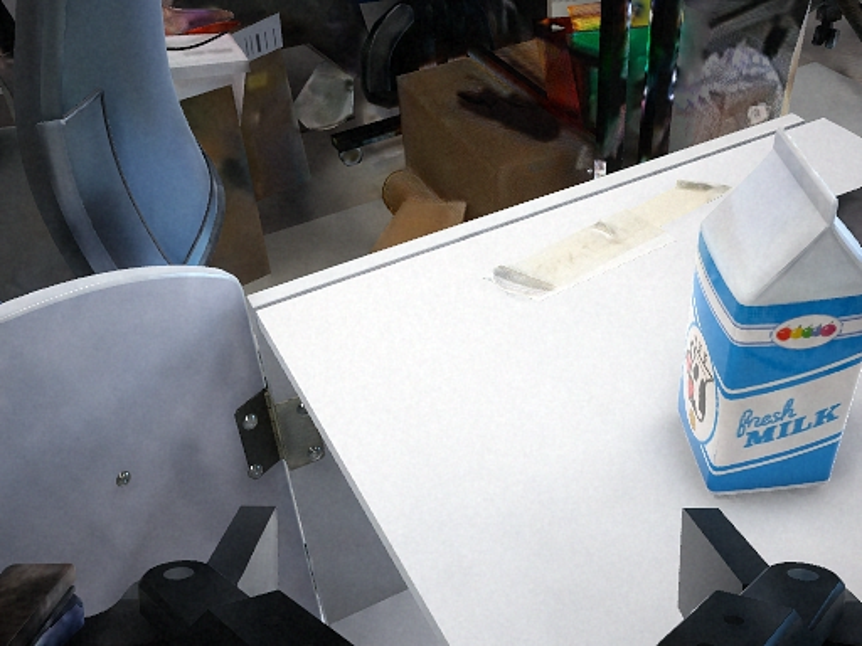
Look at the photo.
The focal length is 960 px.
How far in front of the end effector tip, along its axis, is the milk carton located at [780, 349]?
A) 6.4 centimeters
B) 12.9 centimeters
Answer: A) 6.4 centimeters
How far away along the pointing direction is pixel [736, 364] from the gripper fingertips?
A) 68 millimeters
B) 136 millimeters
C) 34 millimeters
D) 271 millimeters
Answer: A) 68 millimeters
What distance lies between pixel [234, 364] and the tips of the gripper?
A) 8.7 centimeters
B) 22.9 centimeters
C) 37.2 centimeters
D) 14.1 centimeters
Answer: B) 22.9 centimeters
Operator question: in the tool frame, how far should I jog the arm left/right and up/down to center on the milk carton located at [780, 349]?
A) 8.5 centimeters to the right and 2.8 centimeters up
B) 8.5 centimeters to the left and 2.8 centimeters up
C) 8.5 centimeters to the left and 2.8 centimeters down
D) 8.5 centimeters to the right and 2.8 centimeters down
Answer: A) 8.5 centimeters to the right and 2.8 centimeters up
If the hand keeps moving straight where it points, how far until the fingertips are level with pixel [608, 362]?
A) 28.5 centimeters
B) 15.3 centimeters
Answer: B) 15.3 centimeters
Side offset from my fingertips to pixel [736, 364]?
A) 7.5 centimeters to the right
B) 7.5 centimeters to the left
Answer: A) 7.5 centimeters to the right
